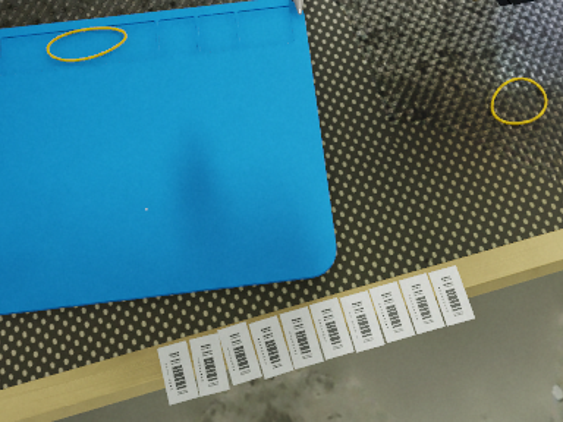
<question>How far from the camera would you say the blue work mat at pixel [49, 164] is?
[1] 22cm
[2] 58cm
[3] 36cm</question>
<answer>[2]</answer>
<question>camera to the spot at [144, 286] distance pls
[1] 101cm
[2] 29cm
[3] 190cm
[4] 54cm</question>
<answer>[4]</answer>
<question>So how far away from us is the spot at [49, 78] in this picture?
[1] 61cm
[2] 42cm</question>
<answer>[1]</answer>
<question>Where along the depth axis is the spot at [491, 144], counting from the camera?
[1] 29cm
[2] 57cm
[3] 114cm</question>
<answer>[2]</answer>
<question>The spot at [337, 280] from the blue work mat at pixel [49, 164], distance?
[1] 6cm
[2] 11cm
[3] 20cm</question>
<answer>[3]</answer>
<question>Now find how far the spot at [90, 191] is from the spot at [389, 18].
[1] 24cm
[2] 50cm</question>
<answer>[1]</answer>
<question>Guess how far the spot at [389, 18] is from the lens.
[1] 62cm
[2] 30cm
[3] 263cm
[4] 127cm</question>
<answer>[1]</answer>
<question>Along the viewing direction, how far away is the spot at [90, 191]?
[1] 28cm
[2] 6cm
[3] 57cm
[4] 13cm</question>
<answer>[3]</answer>
